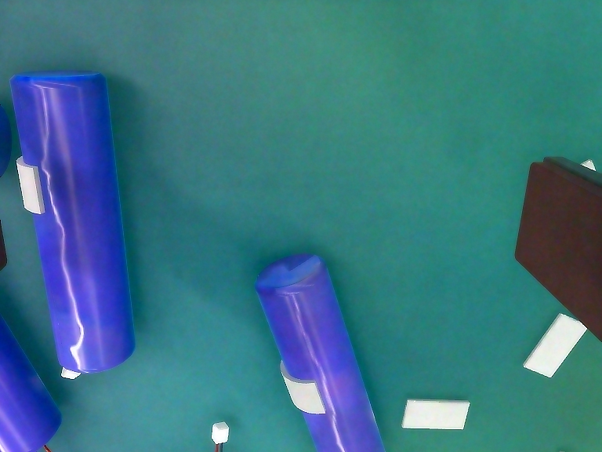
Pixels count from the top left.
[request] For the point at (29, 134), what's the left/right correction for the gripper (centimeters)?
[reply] Left 5 cm.
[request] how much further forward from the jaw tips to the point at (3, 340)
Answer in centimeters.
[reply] 2 cm.
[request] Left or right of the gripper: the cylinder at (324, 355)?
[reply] Right.
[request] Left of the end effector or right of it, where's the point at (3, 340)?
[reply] Left.
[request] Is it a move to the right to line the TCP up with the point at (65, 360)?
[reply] No.
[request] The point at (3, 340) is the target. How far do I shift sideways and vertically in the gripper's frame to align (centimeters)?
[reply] Left 6 cm, then down 4 cm.
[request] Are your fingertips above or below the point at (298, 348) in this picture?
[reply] Above.
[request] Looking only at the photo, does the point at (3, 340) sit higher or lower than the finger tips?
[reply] Lower.
